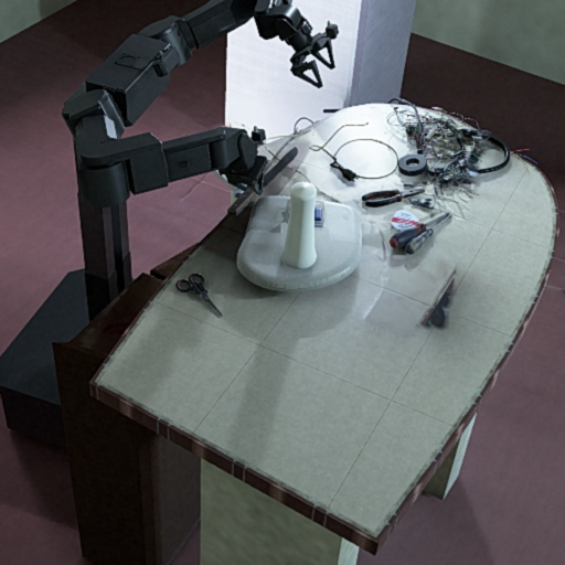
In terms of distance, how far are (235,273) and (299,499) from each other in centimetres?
61.6

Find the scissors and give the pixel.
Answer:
(198, 289)

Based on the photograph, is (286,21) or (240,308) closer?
(240,308)

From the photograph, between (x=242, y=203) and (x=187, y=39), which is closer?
(x=242, y=203)

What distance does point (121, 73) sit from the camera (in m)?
2.437

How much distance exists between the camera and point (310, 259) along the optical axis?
85.04 inches

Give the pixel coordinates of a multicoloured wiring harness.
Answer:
(465, 132)

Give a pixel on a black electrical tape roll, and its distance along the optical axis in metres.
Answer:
[413,172], 2.518 metres

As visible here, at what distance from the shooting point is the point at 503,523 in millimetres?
3088

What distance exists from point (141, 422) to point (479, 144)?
49.11 inches

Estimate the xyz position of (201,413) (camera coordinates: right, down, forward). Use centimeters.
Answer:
(-15.8, 25.4, 192.0)

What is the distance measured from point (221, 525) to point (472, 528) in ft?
3.566

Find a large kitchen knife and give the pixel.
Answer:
[294, 153]

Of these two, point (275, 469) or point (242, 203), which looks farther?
point (242, 203)

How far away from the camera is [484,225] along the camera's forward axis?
2.403 m

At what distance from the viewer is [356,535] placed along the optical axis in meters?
1.751

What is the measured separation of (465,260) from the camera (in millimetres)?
2301

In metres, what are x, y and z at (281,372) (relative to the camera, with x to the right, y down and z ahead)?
(-0.001, 0.183, 2.011)

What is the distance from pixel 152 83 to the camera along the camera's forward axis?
2.517m

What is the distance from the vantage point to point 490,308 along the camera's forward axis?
2.188m

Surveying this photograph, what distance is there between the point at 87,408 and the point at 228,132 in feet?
2.529
